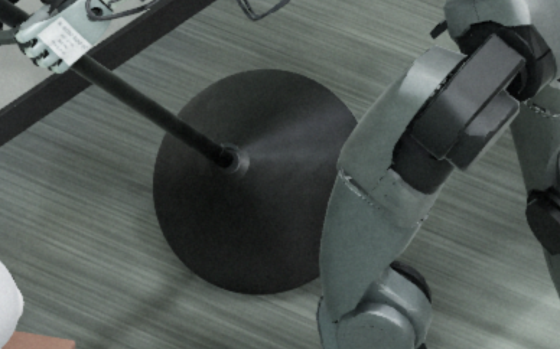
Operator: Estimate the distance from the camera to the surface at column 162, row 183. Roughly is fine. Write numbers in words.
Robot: Four hundred seventy-seven centimetres
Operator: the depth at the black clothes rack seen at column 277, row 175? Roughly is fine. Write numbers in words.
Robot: Four hundred sixty-five centimetres
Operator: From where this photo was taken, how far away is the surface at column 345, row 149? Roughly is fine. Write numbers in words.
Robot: Three hundred ninety-four centimetres
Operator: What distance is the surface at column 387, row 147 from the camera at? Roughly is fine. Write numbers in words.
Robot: Three hundred eighty-nine centimetres
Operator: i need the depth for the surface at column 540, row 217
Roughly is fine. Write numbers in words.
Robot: Four hundred twenty-six centimetres
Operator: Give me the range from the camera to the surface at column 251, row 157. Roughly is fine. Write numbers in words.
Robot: Four hundred sixty-three centimetres
